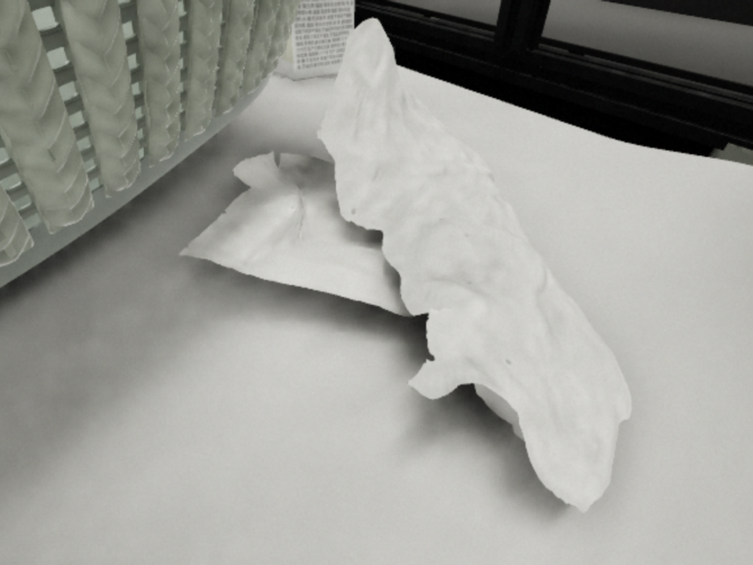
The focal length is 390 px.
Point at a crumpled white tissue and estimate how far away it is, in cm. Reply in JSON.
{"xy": [433, 181], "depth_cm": 9.0}
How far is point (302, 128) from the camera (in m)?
0.161
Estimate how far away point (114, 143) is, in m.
0.064
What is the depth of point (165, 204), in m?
0.114
